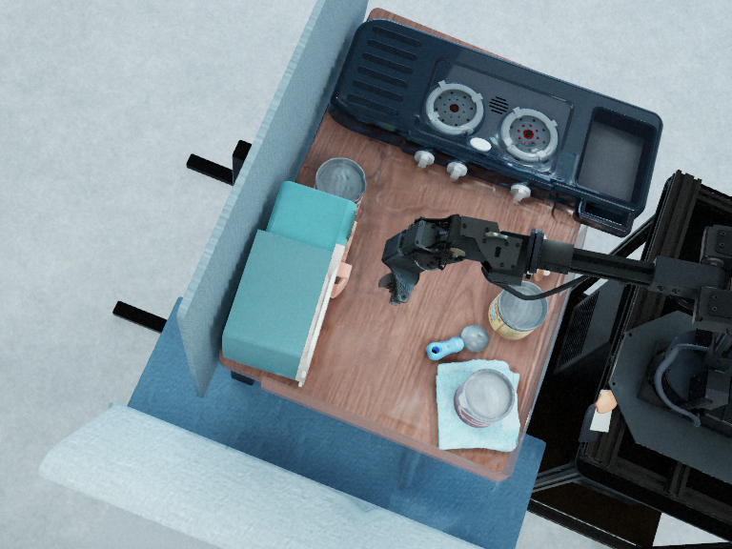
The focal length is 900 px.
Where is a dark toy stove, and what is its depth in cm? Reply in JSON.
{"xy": [395, 93], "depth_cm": 125.9}
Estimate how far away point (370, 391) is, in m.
1.170
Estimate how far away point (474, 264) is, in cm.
124.3
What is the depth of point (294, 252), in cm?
106.6
